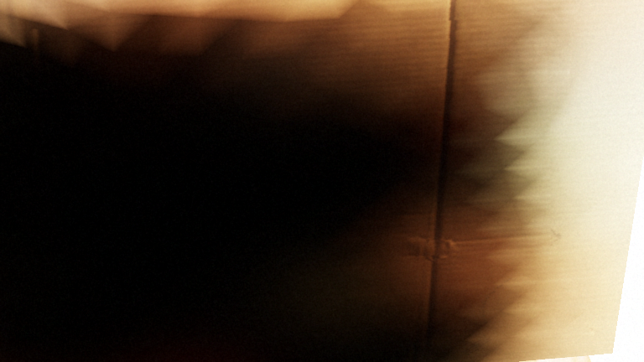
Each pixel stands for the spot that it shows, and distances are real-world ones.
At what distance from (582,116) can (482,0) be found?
0.592 feet

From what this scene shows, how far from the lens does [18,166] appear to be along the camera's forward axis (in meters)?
1.936

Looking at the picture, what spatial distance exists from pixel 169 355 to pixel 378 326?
0.218 m

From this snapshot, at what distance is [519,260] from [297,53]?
0.365 m

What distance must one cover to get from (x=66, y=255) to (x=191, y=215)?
129 millimetres

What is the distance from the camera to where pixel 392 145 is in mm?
1984

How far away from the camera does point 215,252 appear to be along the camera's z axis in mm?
2040

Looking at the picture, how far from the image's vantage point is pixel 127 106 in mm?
1910

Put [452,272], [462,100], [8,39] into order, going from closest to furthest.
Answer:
[8,39] < [462,100] < [452,272]

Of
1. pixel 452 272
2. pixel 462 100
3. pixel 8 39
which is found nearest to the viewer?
pixel 8 39

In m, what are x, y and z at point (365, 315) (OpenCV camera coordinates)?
(0.045, 0.139, 2.124)

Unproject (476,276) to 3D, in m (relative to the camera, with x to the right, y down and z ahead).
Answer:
(0.159, 0.098, 2.112)

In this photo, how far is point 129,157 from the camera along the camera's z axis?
1.948 metres

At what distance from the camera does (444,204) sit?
6.701 ft

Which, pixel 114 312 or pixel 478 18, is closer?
pixel 478 18

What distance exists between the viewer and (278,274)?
2070mm

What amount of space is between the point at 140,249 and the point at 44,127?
0.180 meters

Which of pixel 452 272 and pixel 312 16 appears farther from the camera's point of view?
pixel 452 272

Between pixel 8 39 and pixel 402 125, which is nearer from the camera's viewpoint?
pixel 8 39

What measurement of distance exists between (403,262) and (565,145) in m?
0.207

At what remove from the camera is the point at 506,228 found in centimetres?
207.5

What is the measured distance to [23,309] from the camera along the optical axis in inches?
80.78

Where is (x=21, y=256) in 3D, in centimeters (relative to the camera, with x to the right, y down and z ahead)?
(-29.3, 7.4, 200.8)
